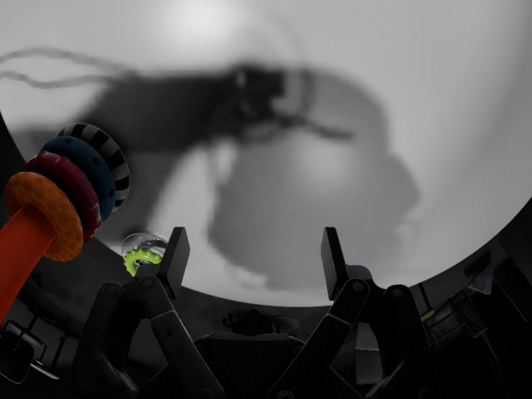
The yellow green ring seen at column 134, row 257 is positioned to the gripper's left.
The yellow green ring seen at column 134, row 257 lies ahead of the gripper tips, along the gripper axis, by 5.2 cm.
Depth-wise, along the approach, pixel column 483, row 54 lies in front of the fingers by 10.1 cm.
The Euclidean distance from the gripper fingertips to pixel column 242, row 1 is 16.8 cm.
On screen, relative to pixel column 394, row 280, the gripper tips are higher.
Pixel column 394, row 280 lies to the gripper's right.
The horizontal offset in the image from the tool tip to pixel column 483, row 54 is 23.5 cm right.
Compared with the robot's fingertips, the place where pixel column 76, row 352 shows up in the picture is lower.
